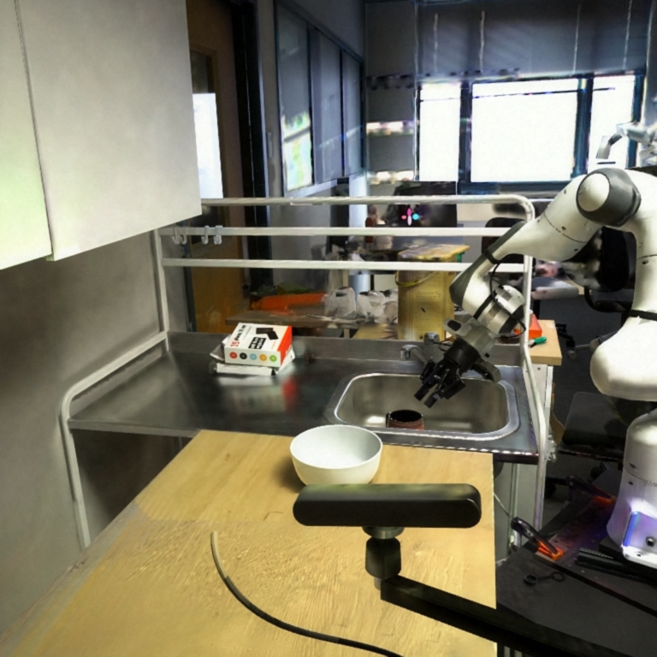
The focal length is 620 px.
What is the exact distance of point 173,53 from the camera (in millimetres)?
1373

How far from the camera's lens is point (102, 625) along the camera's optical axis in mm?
851

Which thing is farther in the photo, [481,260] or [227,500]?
[481,260]

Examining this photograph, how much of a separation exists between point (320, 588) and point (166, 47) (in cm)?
112.9

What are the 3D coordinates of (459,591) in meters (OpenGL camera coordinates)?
(0.188, -0.377, -0.892)

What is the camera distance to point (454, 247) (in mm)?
1974

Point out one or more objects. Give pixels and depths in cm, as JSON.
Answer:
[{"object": "white bowl", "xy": [362, 448], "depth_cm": 125.6}, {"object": "cabinet door", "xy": [128, 182], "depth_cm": 121.1}]

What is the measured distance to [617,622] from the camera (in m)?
1.042

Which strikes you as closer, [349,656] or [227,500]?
[349,656]

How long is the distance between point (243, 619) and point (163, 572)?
0.170 meters

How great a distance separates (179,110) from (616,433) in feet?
6.298

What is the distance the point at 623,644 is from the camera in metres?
0.996

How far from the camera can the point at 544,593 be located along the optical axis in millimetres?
1113

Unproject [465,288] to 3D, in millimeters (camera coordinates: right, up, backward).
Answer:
(319, 92, -1443)

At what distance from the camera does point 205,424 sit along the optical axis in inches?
57.76

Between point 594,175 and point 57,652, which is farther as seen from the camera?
point 594,175

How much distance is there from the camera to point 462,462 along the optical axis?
4.091 ft

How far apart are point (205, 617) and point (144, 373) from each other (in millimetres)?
1066
